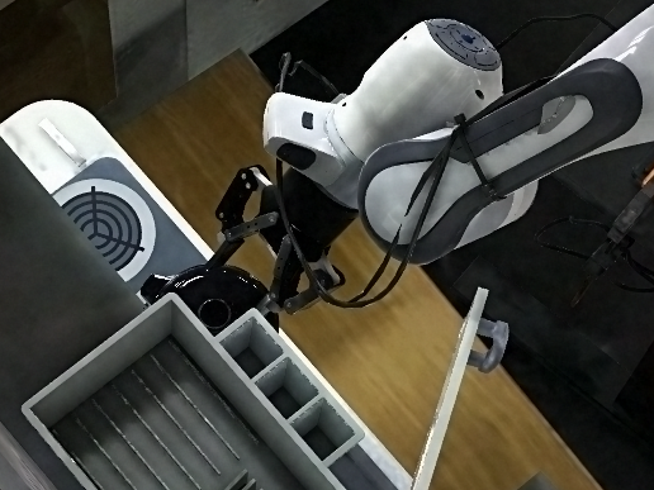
**Question:** The spot at <269, 362> is how far from the camera? Give it in cm. Leave out the unit.
**Answer:** 168

**Question:** Identify the one closer to the camera: the spot at <550, 91> or the spot at <171, 29>.
**Answer:** spot at <550, 91>

**Question:** What depth would a depth sensor at the camera report for the spot at <223, 20>? Give it in cm. Leave out the unit.
**Answer:** 297

**Question:** Is it more than 90 cm from the camera to the spot at <320, 128>? Reply YES or NO.
**Answer:** YES

**Question:** What's the distance to the spot at <408, 67> from the camera position? Give it in cm. Leave out the unit.
**Answer:** 177

**Question:** From this vantage point, how far off is the spot at <275, 379>? Give it in cm. Leave out the unit.
**Answer:** 166

